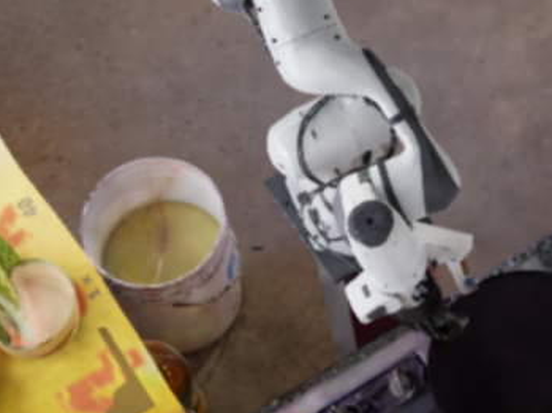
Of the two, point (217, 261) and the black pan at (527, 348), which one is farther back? Point (217, 261).
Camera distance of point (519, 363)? 10.5ft.
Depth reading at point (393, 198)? 9.6ft.
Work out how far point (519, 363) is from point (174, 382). 3.3ft.
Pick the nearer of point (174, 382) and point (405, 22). Point (174, 382).
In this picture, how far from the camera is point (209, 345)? 14.1ft.
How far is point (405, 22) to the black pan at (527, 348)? 5.1ft.
